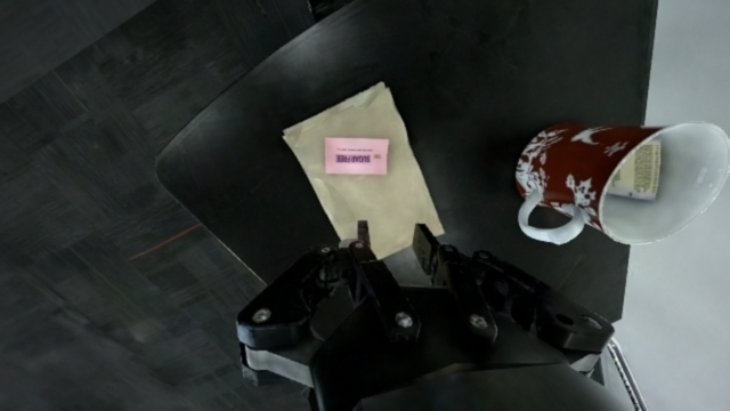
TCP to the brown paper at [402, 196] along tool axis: 0.072 metres
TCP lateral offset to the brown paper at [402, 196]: 0.025 metres right
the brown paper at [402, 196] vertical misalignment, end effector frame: 0.007 metres up
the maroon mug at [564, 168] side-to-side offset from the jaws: 0.154 metres right
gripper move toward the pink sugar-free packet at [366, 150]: 0.014 metres left, 0.057 metres up, 0.069 metres forward
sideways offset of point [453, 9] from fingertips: 0.062 metres right
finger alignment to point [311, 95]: 0.065 metres left, 0.107 metres up
